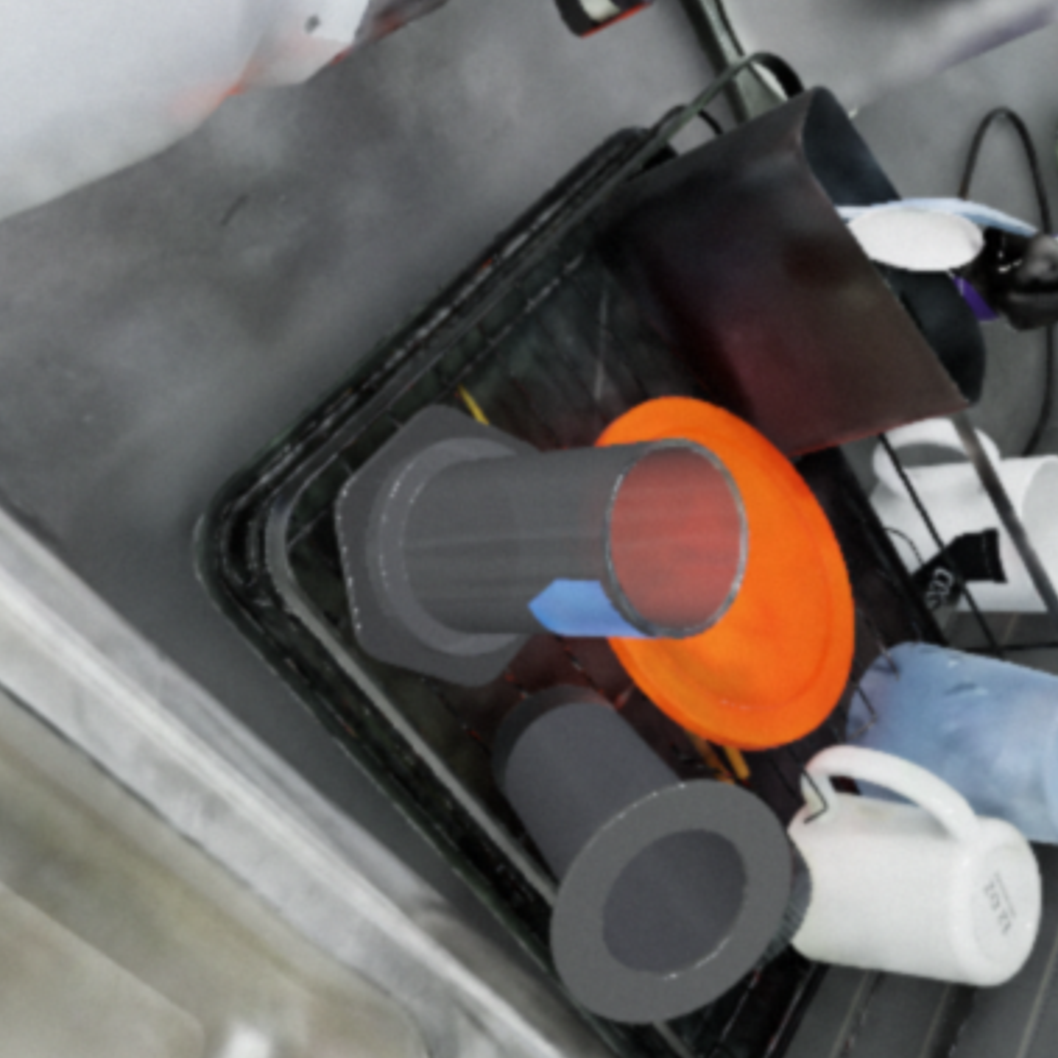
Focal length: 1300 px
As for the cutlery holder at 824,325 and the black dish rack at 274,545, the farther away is the cutlery holder.
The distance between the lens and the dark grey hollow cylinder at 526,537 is 41.2 cm.
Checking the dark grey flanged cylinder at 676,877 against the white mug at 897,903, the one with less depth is the dark grey flanged cylinder.
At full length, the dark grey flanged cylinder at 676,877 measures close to 12.0 cm.
